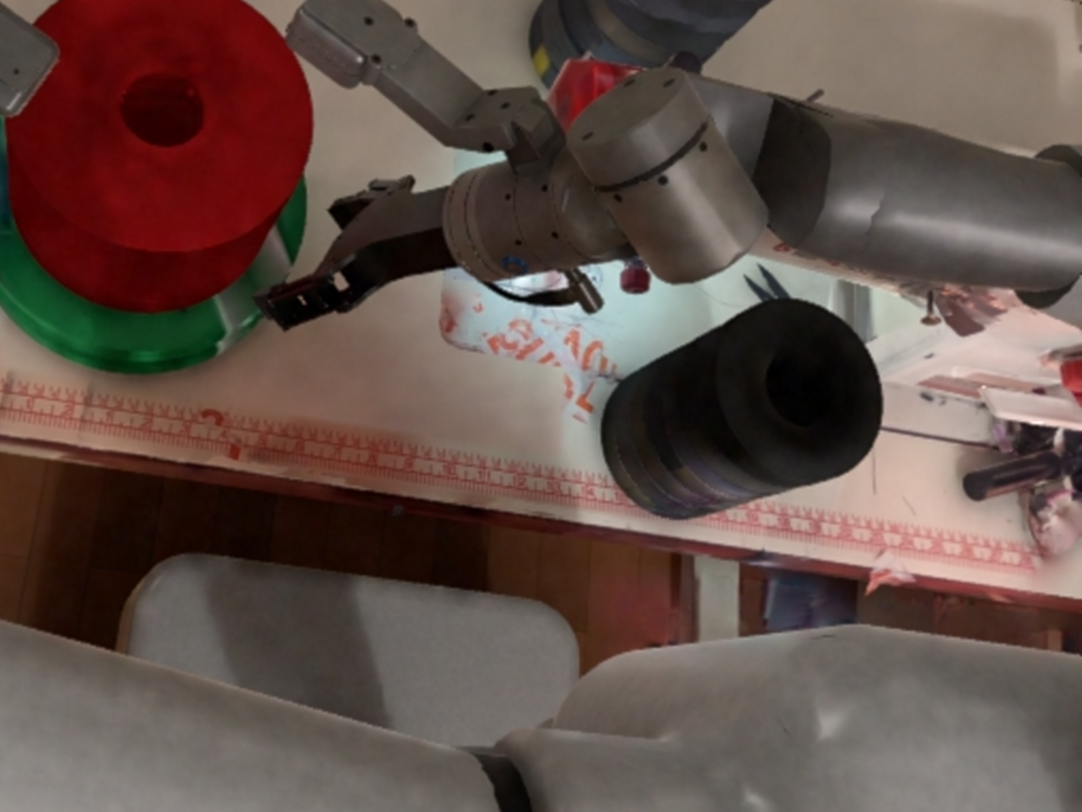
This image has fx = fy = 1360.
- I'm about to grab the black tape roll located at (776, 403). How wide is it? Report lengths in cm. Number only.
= 11.0
